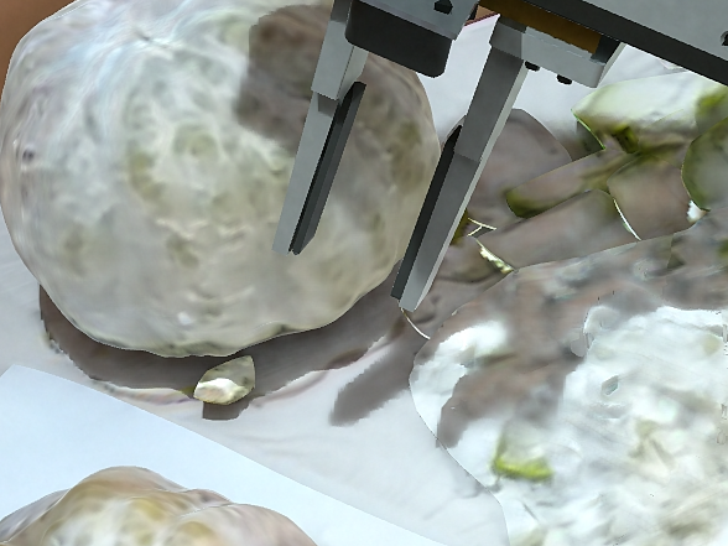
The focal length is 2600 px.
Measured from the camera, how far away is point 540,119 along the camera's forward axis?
30.51 inches

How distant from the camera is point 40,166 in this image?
0.69 meters

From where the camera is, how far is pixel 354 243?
2.266 feet

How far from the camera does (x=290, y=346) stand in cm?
72.4

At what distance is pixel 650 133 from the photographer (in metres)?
0.74

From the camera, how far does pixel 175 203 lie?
0.67m

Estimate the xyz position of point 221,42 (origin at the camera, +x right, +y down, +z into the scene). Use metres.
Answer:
(-0.038, -0.061, 0.685)

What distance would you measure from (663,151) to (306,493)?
149 millimetres

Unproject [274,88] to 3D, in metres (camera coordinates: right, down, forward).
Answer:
(-0.024, -0.048, 0.682)

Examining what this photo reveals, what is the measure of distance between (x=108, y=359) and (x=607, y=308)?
15.2 centimetres

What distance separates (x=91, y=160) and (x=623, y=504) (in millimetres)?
165

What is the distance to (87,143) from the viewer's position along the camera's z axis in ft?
2.23

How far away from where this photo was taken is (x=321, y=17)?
704 millimetres

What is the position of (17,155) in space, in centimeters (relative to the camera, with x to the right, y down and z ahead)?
(-9.3, -3.1, 69.5)

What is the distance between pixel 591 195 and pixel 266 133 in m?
0.10

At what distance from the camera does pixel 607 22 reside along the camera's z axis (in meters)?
0.58

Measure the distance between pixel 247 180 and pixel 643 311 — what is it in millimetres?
108

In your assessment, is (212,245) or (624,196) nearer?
(212,245)

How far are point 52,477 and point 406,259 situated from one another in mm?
127
